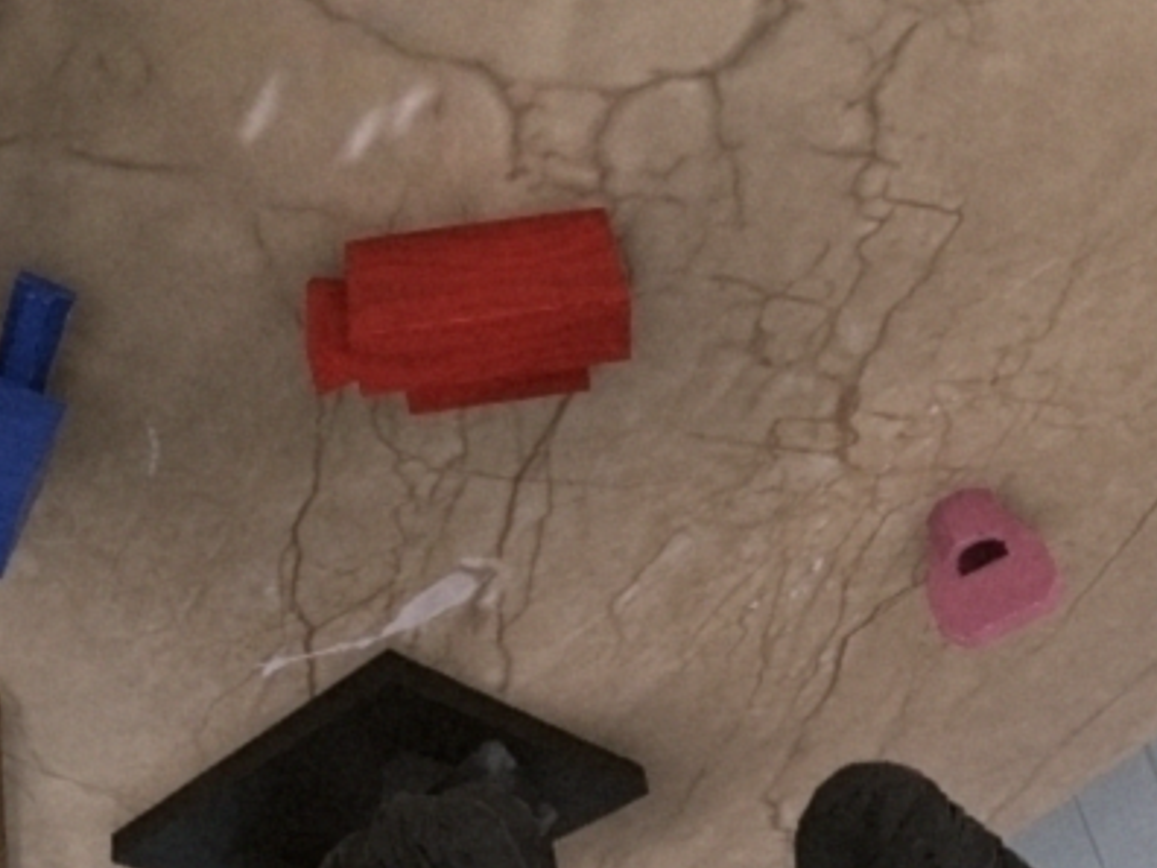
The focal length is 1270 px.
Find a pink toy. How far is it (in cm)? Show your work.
Location: (1009, 568)
Edge pixels: (949, 496), (1013, 631)
Size in the image = √((1013 − 949)² + (631 − 496)²) = 149 px
True size ≈ 4.6 cm
Depth = focal length × true size / size in the image = 1270 × 4.6 / 149 = 39.2 cm
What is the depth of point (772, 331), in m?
0.313
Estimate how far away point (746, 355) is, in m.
0.318
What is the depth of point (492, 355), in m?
0.259
